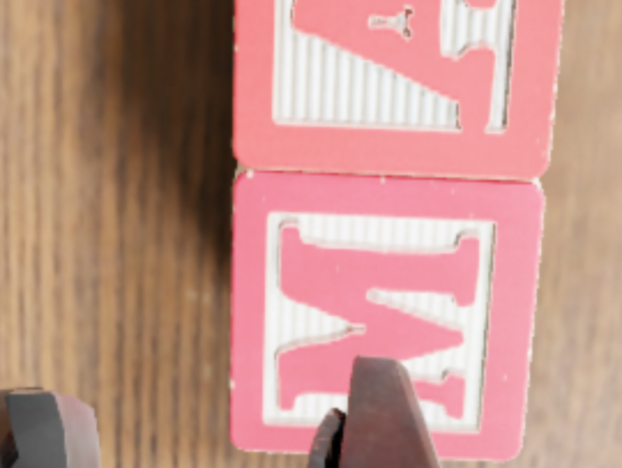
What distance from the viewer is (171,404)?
0.623ft

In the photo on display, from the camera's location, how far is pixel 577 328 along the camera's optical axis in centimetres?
18.5

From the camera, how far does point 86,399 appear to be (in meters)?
0.19

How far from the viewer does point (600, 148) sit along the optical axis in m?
0.18

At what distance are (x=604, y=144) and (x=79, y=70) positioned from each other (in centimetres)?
6.0

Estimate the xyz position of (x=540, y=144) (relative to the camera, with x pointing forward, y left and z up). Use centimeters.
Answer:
(14.5, -2.1, 0.8)

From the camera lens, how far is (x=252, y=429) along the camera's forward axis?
0.514 ft

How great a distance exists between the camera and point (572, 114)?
0.576 ft

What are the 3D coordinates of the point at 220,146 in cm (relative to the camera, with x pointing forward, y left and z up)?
(17.8, 1.0, 1.0)

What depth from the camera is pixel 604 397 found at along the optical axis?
7.39 inches

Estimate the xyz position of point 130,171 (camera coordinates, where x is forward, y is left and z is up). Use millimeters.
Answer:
(180, 21, 7)

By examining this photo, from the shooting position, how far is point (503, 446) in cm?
15.6

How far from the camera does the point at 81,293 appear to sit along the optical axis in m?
0.18

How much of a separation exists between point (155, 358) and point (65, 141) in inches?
1.12
